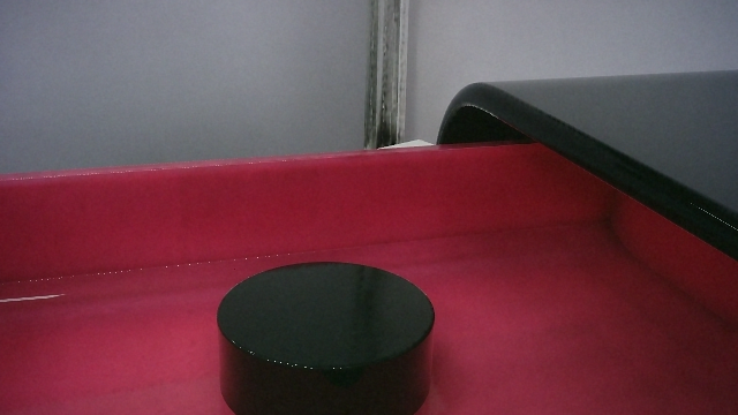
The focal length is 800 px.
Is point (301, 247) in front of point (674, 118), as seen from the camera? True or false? False.
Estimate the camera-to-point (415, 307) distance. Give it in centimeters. 16.8
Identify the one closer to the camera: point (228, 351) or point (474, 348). point (228, 351)
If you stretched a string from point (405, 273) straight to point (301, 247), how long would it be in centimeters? 2.9
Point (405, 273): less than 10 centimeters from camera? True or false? False.
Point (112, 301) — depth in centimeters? 19.9
